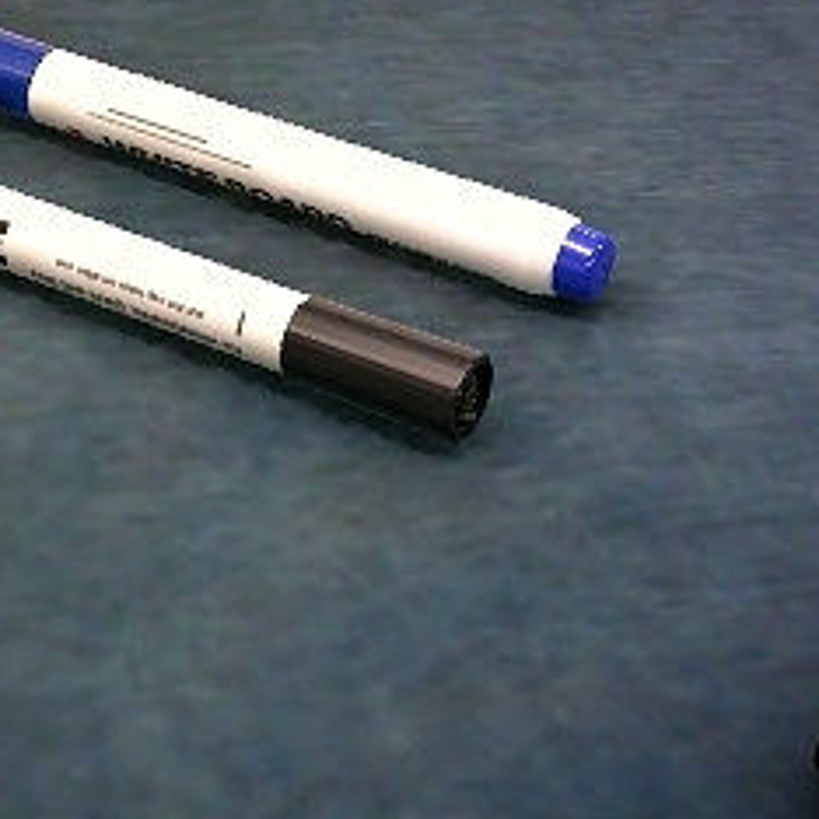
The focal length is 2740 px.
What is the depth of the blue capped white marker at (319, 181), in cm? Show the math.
Real size ≈ 1.4 cm
Edge pixels: (309, 213), (334, 140)
Apparent size = √((334 − 309)² + (213 − 140)²) = 77 px
Distance = focal length × real size ÷ apparent size = 2740 × 1.4 ÷ 77 = 49.8 cm
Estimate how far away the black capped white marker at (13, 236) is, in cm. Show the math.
Real size ≈ 1.4 cm
Edge pixels: (2, 269), (28, 196)
Apparent size = √((28 − 2)² + (269 − 196)²) = 77 px
Distance = focal length × real size ÷ apparent size = 2740 × 1.4 ÷ 77 = 49.8 cm
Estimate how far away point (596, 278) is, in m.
0.478
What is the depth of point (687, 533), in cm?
42.8
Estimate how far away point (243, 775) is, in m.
0.378
